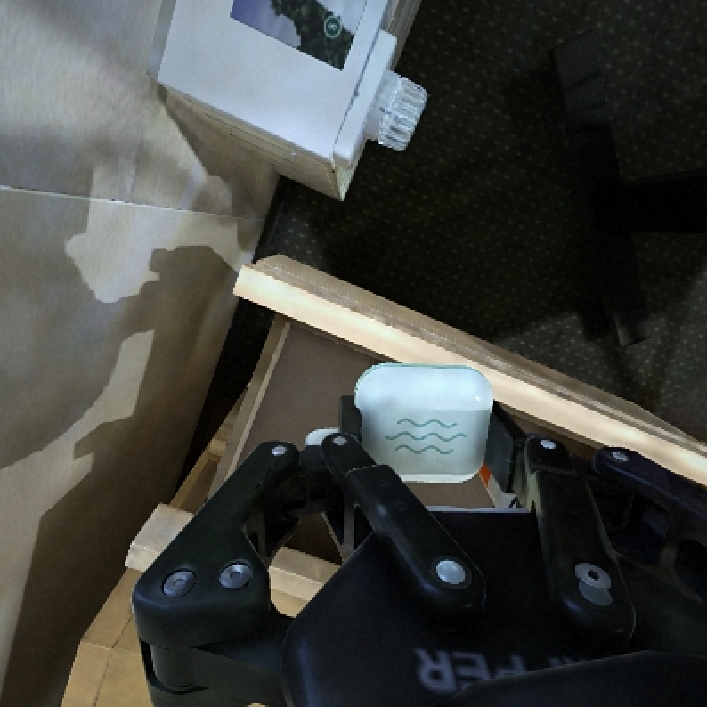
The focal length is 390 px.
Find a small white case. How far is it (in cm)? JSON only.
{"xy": [446, 422], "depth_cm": 14.4}
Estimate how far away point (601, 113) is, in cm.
71.7
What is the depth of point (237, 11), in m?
0.237
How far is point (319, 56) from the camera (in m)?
0.244
